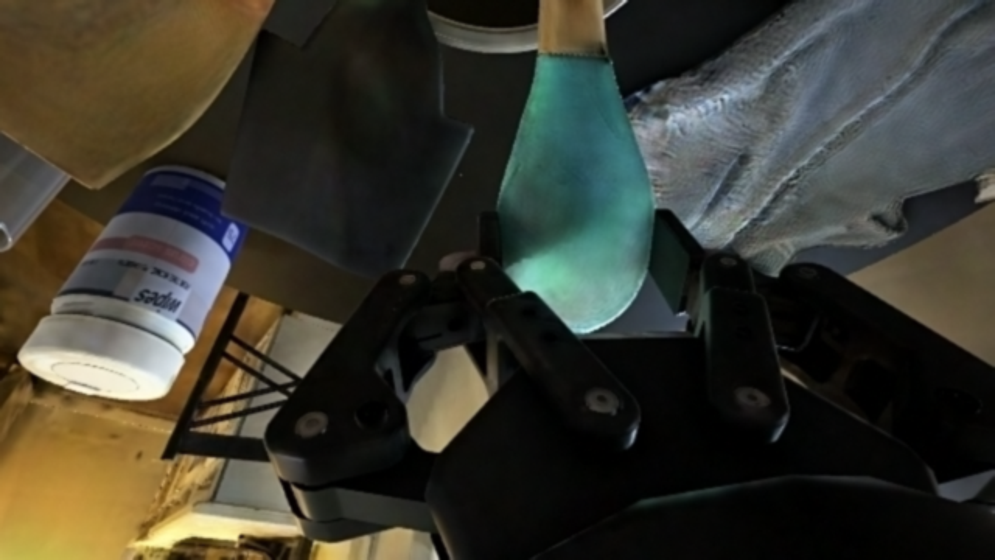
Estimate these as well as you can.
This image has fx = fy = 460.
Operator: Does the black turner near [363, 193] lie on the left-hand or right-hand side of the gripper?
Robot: Left.
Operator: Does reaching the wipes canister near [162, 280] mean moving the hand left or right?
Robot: Left.
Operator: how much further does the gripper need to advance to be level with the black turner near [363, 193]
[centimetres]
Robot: About 3.3 cm.
